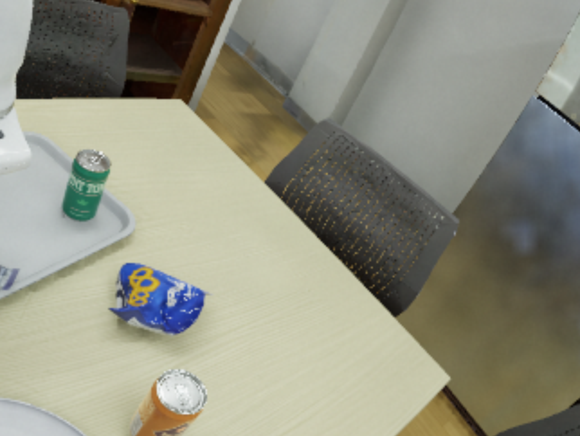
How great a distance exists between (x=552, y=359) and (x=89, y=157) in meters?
1.613

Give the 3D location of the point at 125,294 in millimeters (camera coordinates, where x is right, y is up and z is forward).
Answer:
(-217, -106, 646)

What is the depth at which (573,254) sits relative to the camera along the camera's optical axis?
4.954 feet

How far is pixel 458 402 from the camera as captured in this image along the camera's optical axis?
73.77 inches

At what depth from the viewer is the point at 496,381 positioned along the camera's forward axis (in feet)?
5.633

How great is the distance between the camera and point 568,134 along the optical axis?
4.901ft

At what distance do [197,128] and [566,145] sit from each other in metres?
1.197

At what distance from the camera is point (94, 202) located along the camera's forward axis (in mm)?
713

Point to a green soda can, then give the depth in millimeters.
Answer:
(90, 181), 680 millimeters

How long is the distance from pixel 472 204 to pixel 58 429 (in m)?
1.609

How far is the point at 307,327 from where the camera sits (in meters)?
0.807

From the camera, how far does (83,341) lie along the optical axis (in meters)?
0.581

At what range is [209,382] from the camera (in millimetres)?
633

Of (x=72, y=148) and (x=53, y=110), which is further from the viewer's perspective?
(x=53, y=110)

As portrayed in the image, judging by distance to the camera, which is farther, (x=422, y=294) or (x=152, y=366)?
(x=422, y=294)

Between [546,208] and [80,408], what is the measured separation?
1546 mm

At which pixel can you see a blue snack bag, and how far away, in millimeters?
(143, 308), 607 millimeters

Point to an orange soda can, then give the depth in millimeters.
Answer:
(166, 413), 461 millimeters

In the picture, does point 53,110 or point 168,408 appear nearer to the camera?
point 168,408

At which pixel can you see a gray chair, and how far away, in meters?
(289, 166), 1.211 meters

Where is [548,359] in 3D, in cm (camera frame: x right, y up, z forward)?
(91.7, -50.2, 157.9)
